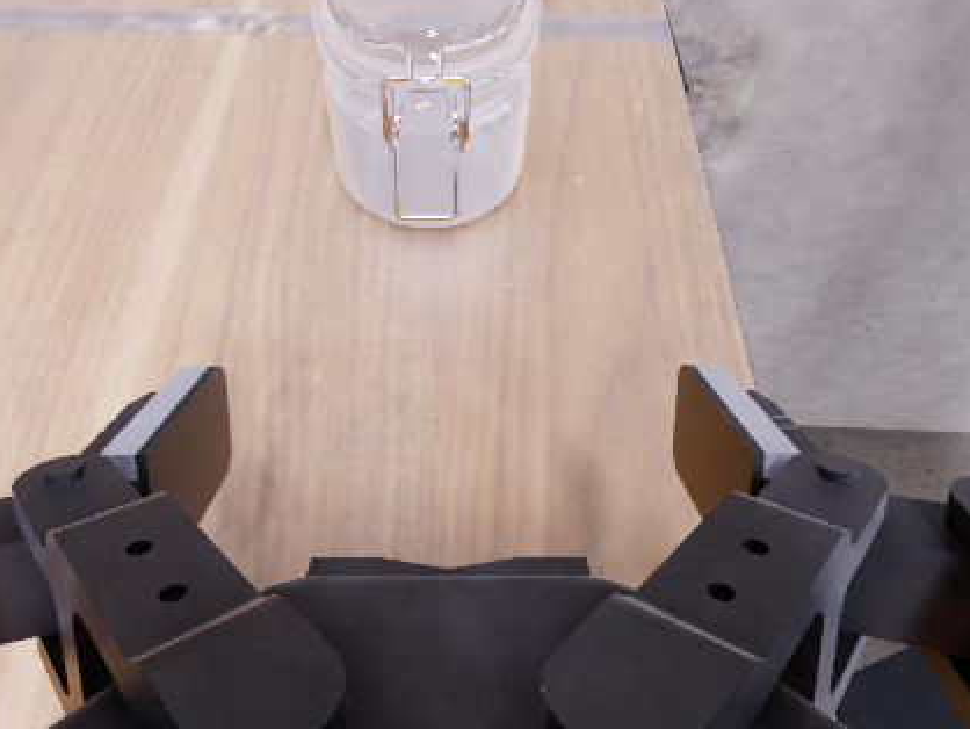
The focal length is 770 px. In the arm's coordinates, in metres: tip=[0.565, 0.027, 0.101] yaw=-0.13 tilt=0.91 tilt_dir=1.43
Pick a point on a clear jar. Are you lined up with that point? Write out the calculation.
Clear jar: at (414, 22)
Spot straight below the gripper: (449, 556)
Gap right in the image ≈ -0.013 m
Gap up in the image ≈ 0.139 m
Image right, in the arm's axes = (cos(yaw), sin(yaw)) = (cos(-0.13), sin(-0.13)) = (0.992, -0.130)
Image up, in the arm's axes = (-sin(yaw), cos(yaw)) = (0.130, 0.992)
Move = gap right · image right + gap up · image up = -0.013 · (0.992, -0.130) + 0.139 · (0.130, 0.992) = (0.005, 0.140) m
New position = tip + move = (0.565, 0.027) + (0.005, 0.140) = (0.570, 0.167) m
Distance to move = √(0.005² + 0.140²) = 0.140 m
Lined up (within 0.02 m)? 0.140 ≥ 0.02, so no
